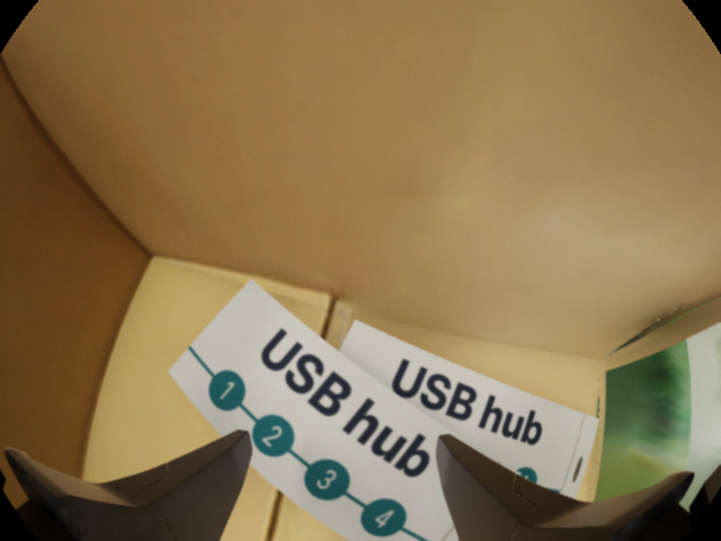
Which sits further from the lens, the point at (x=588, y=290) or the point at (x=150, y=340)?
The point at (x=150, y=340)
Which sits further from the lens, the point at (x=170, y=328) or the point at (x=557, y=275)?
The point at (x=170, y=328)
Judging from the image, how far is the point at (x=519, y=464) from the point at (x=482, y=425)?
3.4 centimeters
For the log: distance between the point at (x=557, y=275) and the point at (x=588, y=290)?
2.7 centimeters
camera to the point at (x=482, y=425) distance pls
12.5 centimeters
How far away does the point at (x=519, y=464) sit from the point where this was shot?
11.3 centimeters
